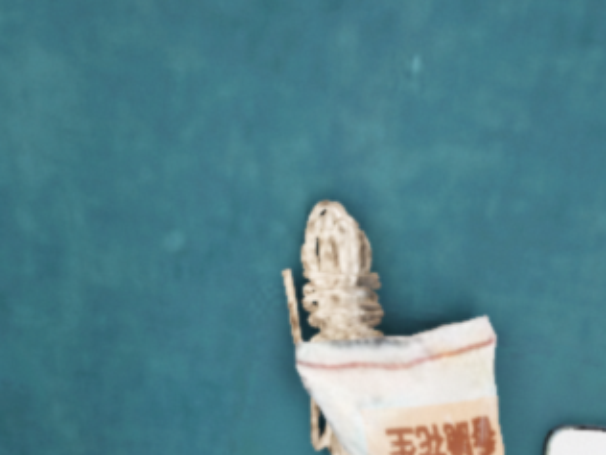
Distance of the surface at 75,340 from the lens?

33.5 centimeters.

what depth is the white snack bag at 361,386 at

30.2 centimeters.

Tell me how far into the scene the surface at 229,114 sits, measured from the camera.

34.3 centimeters.

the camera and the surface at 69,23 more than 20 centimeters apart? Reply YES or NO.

YES.

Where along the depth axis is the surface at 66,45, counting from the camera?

33.4 centimeters.

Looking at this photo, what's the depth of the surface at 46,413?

33.4 centimeters.

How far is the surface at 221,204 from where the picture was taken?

34.3 centimeters.

